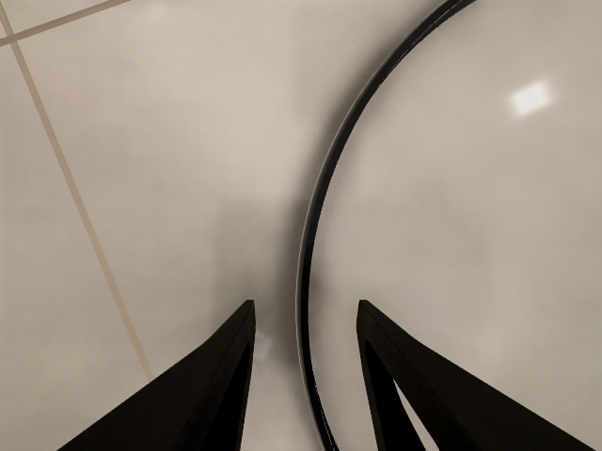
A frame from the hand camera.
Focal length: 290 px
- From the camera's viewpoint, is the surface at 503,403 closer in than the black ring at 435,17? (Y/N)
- Y
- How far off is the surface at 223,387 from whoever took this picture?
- 6.7 centimetres
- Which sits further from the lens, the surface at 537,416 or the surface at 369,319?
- the surface at 369,319
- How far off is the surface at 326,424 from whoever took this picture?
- 12.9 centimetres
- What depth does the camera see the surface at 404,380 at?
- 6.7 centimetres
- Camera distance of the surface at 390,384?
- 9.1 centimetres
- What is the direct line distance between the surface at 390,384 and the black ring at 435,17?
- 14.0 centimetres
